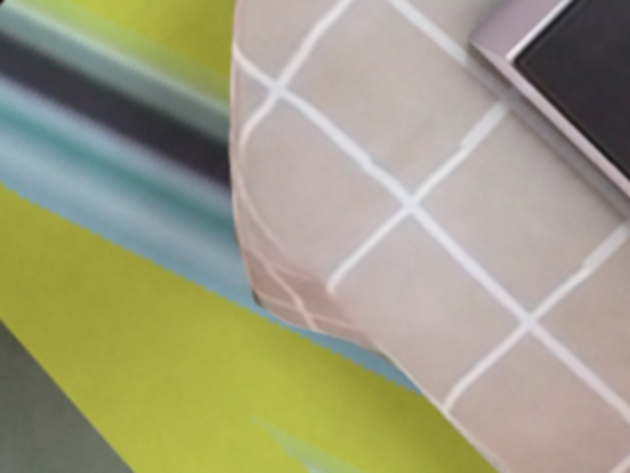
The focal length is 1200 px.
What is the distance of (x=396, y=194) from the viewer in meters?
0.31

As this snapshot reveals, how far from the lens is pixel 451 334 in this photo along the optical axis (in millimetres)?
319

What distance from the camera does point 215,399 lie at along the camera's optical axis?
1.858 ft

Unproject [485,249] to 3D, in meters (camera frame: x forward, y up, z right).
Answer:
(0.312, -0.003, 0.044)

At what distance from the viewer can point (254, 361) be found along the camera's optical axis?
55.9cm

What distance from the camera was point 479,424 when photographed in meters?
0.33

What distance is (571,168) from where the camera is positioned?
0.30 meters

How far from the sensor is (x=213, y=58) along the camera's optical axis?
0.52m

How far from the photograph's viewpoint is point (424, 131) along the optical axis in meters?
0.30

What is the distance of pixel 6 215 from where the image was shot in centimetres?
55.3

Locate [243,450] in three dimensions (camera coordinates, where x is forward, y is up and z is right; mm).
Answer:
(572, -100, -34)
